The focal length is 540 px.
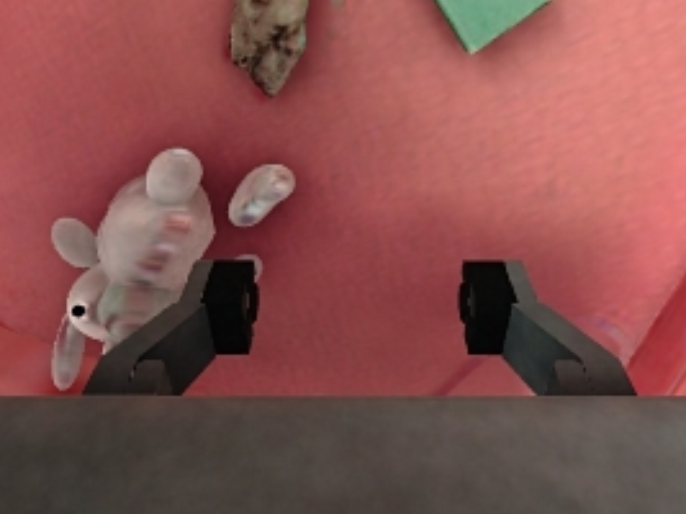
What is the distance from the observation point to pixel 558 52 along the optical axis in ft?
0.541

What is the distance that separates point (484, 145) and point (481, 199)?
0.065 feet

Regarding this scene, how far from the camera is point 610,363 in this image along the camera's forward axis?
0.363 feet

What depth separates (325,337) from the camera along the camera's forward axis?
0.221 meters

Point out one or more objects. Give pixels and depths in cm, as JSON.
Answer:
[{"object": "plush bunny", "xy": [181, 222], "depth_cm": 17.2}]

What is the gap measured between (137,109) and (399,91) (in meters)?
0.091

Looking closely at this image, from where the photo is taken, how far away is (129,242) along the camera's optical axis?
173 mm

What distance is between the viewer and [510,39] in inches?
6.47

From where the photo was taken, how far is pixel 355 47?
16.9 cm

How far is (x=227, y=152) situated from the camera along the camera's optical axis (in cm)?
19.0

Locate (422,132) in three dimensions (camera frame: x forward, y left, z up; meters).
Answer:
(0.180, -0.028, 0.045)

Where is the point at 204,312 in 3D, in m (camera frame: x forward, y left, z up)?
(0.129, 0.031, -0.011)

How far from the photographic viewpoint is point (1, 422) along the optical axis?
9.5cm
